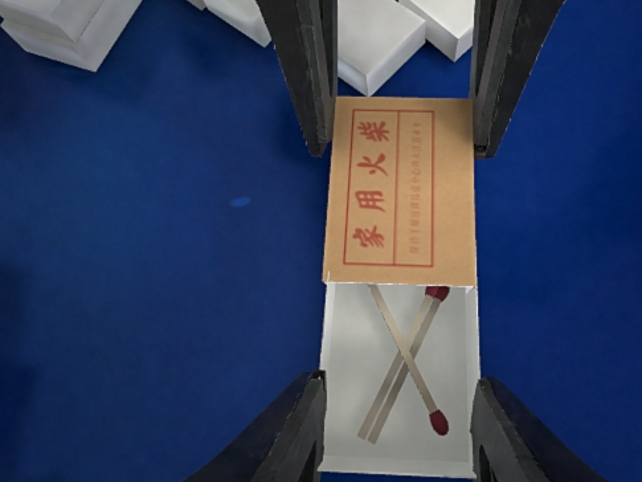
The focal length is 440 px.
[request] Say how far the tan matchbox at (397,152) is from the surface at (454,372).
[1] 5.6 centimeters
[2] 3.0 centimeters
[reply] 1
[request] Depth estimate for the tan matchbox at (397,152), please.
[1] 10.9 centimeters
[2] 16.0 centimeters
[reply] 1
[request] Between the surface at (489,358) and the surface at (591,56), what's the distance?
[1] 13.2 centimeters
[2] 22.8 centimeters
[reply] 1
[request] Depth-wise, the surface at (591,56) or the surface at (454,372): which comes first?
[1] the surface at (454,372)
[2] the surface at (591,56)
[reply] 1
